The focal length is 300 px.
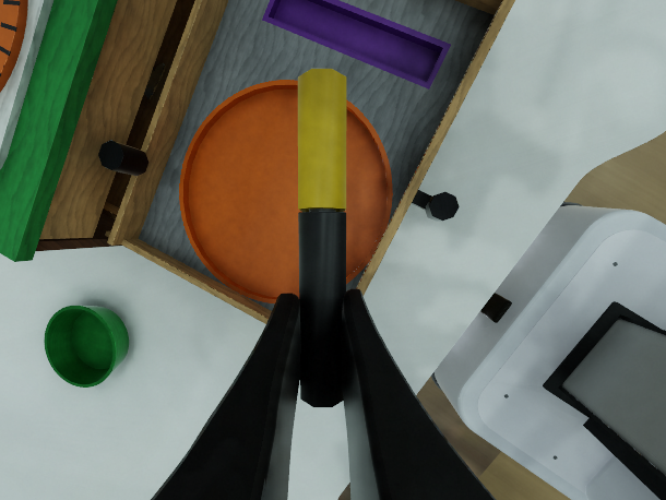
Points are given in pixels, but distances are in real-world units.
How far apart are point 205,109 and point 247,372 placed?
0.18m

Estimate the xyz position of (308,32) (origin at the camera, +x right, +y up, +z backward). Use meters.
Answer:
(-0.015, 0.130, -0.180)

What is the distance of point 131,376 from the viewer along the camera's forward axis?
27.0 centimetres

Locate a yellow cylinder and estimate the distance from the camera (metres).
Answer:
(319, 169), 0.083 metres

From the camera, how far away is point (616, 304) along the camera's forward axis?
0.51 m

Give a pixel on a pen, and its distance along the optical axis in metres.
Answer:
(325,276), 0.085 metres

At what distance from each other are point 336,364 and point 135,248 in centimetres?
16.4

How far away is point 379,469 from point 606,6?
0.29m

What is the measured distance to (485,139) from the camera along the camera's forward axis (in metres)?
0.21

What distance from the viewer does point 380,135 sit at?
0.568 feet

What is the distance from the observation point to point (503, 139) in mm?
211

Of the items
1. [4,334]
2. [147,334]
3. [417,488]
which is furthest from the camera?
[4,334]

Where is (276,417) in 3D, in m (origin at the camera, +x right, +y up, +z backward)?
(-0.011, -0.032, -0.057)

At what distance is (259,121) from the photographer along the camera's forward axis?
189 mm

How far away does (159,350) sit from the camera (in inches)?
10.37

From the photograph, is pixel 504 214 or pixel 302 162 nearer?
pixel 302 162

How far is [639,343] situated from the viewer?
1.497 feet

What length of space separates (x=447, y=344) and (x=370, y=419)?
192 mm

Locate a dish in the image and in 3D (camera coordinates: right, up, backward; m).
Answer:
(86, 333), at (-0.224, -0.076, -0.269)

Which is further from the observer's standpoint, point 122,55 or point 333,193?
point 122,55
